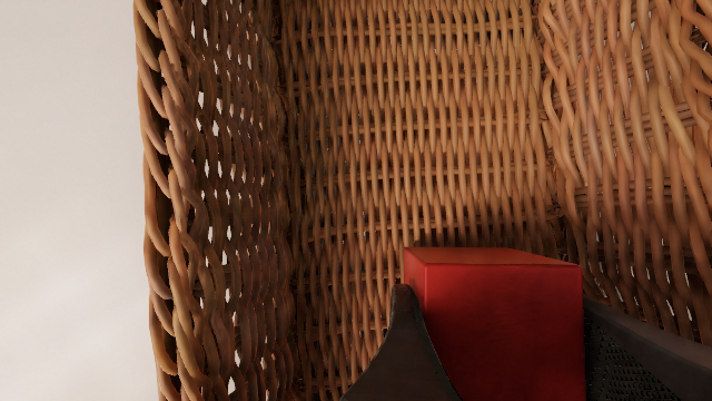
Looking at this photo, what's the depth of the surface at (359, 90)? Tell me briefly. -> It's about 5.9 in away.
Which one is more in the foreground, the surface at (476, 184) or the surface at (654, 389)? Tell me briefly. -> The surface at (654, 389) is the nearer one.
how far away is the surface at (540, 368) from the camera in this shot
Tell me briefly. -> Roughly 3.6 in from the viewpoint.
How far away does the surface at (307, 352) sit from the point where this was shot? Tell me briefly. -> Close to 5.7 in.
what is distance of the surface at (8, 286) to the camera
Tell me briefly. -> Maybe 6.3 in.
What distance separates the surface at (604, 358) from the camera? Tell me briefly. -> It's 3.4 in away.
